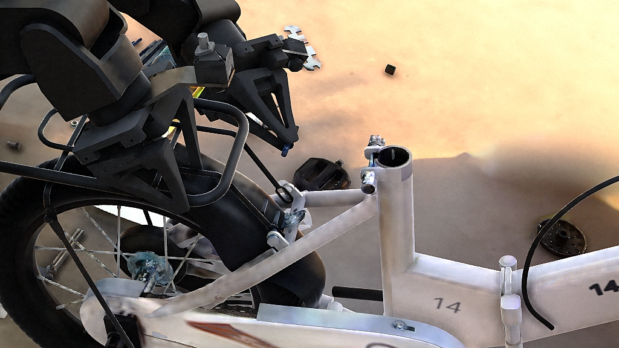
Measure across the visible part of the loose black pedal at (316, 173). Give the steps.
Real span ≈ 8.3 cm
Edge pixels: (293, 175), (347, 172)
Span in pixels = √((347 - 293)² + (175 - 172)²) = 54 px
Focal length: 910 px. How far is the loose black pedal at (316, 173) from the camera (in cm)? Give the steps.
Depth = focal length · real span / span in pixels = 910 · 8.3 / 54 = 139.9 cm
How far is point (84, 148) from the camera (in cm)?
70.8
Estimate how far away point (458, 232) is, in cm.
134.1
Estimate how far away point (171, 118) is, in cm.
73.5
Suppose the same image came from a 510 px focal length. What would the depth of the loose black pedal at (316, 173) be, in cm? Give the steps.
Depth = focal length · real span / span in pixels = 510 · 8.3 / 54 = 78.4 cm
